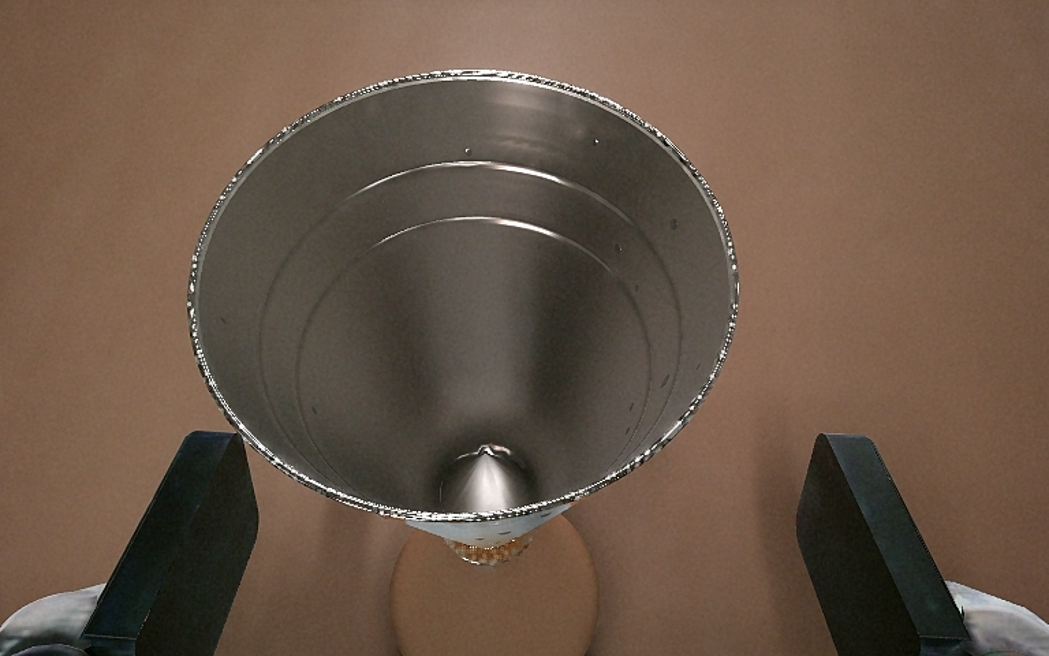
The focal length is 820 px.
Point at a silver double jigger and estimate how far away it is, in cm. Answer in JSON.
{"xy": [458, 237], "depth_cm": 9.7}
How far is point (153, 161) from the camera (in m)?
0.233
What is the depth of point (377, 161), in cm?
8.7
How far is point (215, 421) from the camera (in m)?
0.191
